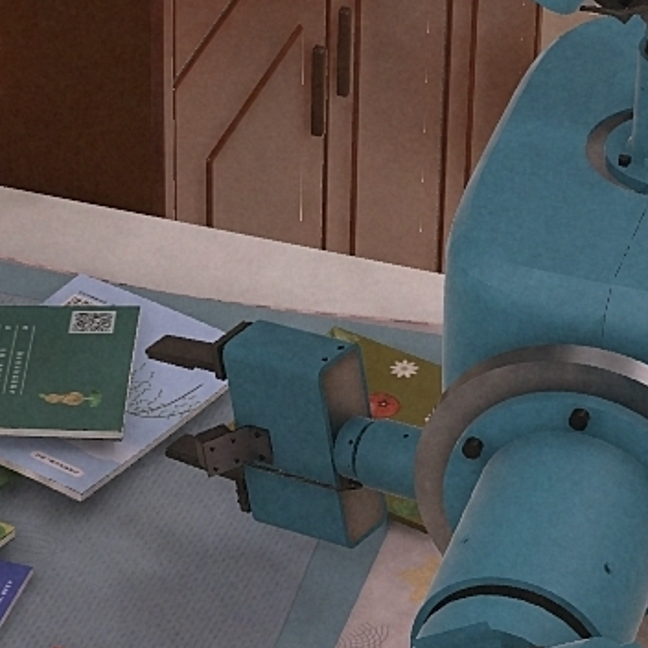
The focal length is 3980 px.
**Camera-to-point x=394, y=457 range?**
approximately 9 ft

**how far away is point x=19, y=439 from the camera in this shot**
approximately 9 ft

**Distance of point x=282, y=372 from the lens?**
approximately 9 ft

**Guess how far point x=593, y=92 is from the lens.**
approximately 7 ft

